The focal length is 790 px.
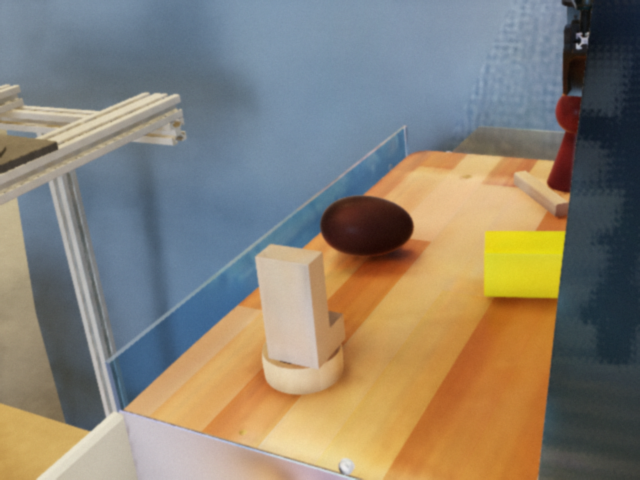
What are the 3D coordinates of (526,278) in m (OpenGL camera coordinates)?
(0.116, -0.022, -0.445)

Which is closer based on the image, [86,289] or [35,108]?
[35,108]

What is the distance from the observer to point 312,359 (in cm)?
37.6

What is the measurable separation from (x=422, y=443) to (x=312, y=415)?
55mm

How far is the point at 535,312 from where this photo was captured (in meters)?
0.437

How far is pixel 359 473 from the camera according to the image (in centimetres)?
33.4

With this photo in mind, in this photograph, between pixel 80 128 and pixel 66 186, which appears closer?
pixel 80 128

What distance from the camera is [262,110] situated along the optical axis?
2.746 feet

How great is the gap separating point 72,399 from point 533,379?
3.017ft

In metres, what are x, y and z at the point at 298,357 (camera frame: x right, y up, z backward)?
(-0.010, -0.056, -0.380)

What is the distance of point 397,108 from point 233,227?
247 millimetres

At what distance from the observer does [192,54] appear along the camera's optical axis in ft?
2.816

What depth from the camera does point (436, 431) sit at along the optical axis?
1.161 feet

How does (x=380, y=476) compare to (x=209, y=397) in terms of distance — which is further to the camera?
(x=209, y=397)

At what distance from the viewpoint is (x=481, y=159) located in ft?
2.173

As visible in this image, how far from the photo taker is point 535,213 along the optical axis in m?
0.556

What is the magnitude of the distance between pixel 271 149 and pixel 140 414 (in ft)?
1.632
